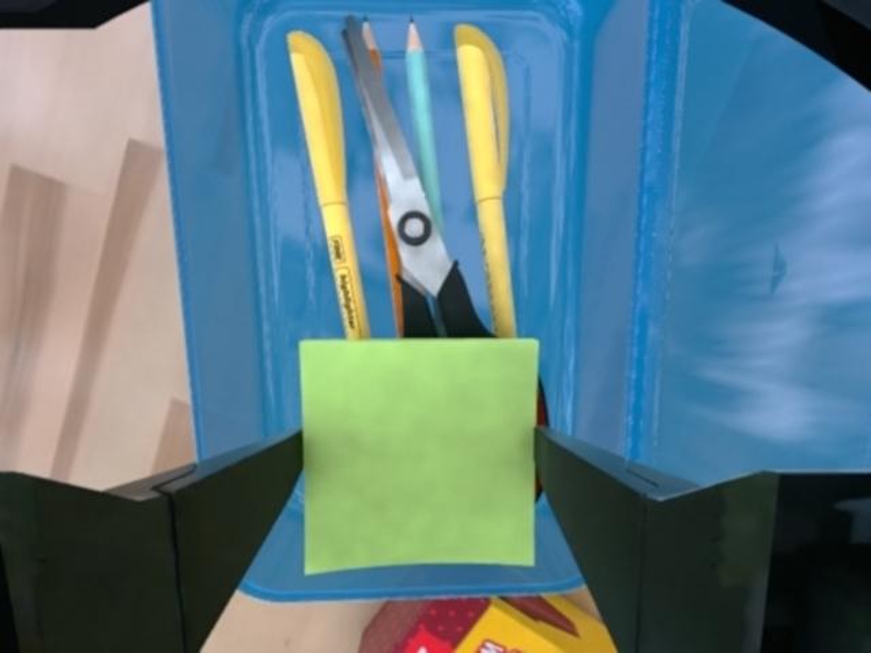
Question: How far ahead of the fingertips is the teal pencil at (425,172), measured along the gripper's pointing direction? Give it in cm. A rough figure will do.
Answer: 2 cm.

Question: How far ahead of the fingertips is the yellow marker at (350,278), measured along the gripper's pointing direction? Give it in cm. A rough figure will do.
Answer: 2 cm.

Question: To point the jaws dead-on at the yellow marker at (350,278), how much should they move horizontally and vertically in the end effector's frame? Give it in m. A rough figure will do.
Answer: 0.03 m to the left, 0.06 m up.

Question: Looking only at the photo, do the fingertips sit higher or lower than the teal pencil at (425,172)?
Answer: Lower.

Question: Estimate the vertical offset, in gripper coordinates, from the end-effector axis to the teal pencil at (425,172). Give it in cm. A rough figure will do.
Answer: 10 cm up.

